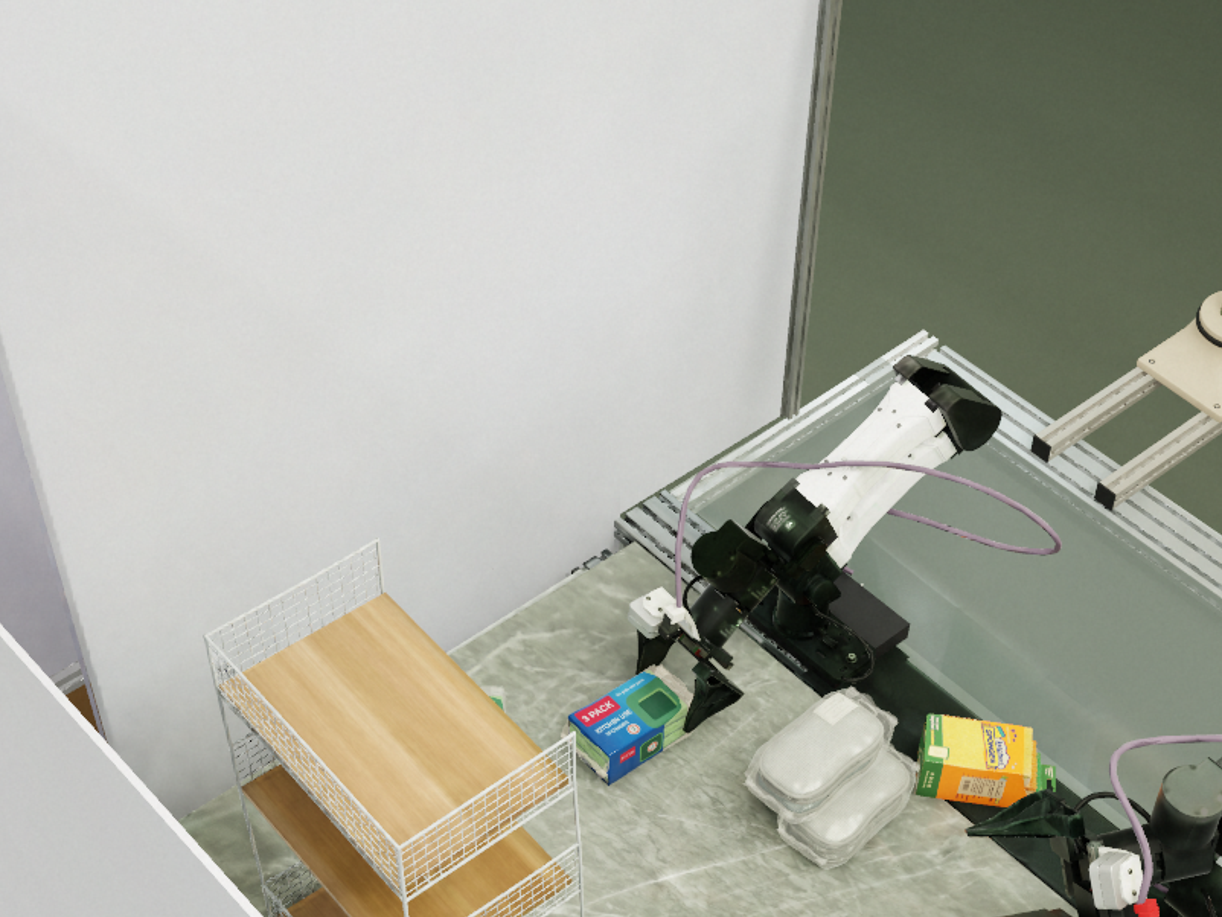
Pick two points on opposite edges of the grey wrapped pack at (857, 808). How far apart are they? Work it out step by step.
Real size ≈ 17.3 cm
Endpoints: (795, 849), (918, 770)
Size in pixels = √((918 - 795)² + (849 - 770)²) = 146 px
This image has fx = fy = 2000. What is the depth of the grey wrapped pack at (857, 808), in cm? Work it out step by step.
Distance = focal length · real size / size in pixels = 2000 · 17.3 / 146 = 237.0 cm
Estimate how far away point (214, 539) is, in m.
2.080
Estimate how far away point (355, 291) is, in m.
2.008
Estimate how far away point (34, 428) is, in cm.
181.7
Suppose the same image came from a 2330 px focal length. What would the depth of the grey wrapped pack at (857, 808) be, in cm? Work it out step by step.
Distance = focal length · real size / size in pixels = 2330 · 17.3 / 146 = 276.1 cm
